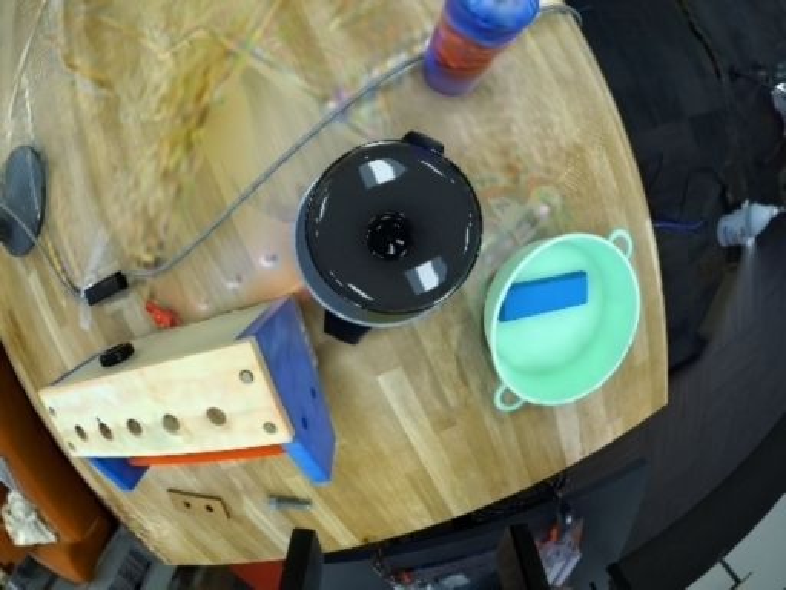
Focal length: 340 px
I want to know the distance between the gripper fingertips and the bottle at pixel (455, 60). 25.9 cm
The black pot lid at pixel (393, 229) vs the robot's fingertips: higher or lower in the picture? higher
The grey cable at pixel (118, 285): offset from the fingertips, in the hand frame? left 28.1 cm / up 2.7 cm / forward 19.2 cm
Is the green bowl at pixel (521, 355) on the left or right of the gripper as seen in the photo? right
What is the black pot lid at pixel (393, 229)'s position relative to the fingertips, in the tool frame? left 0.5 cm / up 7.6 cm / forward 13.6 cm
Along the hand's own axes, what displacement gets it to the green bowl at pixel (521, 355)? right 12.2 cm / down 5.7 cm / forward 22.0 cm
